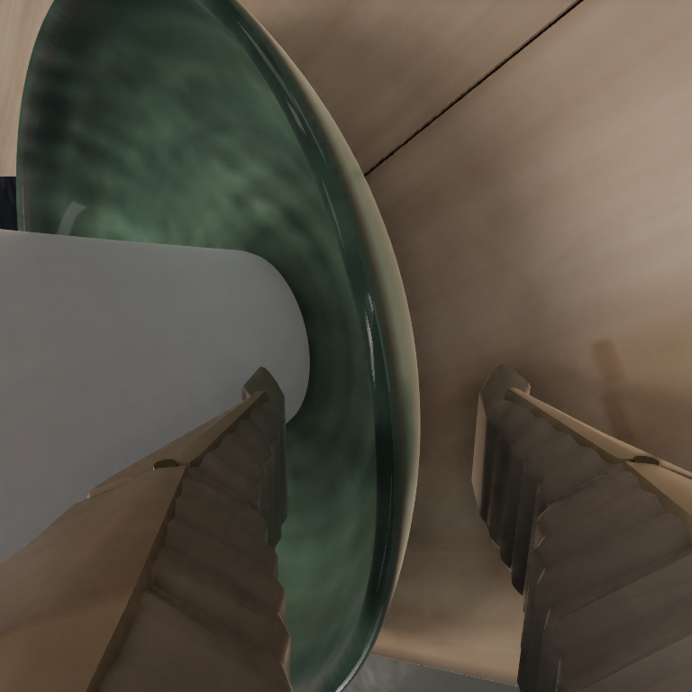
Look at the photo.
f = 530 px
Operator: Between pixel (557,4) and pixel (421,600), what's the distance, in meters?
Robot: Approx. 0.159 m.
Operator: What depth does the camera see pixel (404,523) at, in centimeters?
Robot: Approx. 9.0 cm.
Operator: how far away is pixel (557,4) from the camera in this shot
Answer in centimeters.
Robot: Approx. 10.3 cm.
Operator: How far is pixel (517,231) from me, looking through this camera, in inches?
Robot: Approx. 4.6 in.
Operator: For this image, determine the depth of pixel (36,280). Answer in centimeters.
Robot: Approx. 10.9 cm.
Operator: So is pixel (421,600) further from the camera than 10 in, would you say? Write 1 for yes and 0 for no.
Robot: 0
